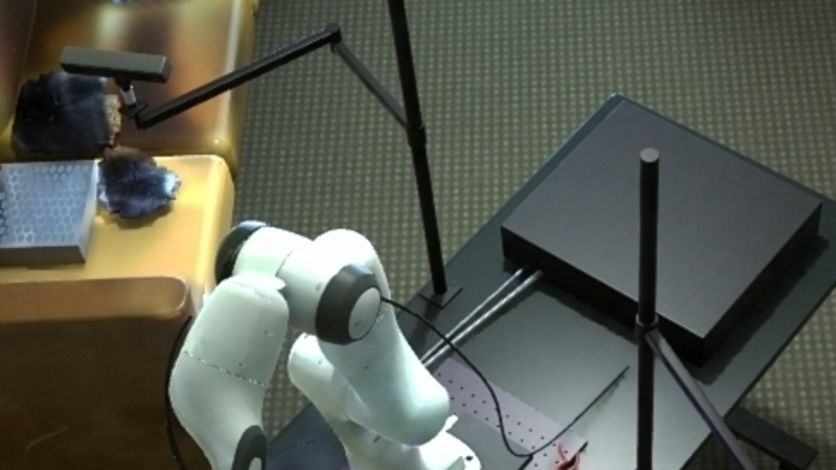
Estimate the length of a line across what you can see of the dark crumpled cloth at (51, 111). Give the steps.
Actual size ≈ 23.6 cm
Edges: (15, 107), (120, 119)
Size in the image = √((120 − 15)² + (119 − 107)²) = 106 px
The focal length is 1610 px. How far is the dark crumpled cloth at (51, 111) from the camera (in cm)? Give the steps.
Depth = focal length × actual size ÷ size in the image = 1610 × 23.6 ÷ 106 = 358.5 cm
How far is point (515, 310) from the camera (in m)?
2.876
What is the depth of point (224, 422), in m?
1.881
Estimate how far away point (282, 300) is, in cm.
191.7
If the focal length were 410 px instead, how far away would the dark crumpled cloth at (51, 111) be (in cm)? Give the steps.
Depth = focal length × actual size ÷ size in the image = 410 × 23.6 ÷ 106 = 91.3 cm
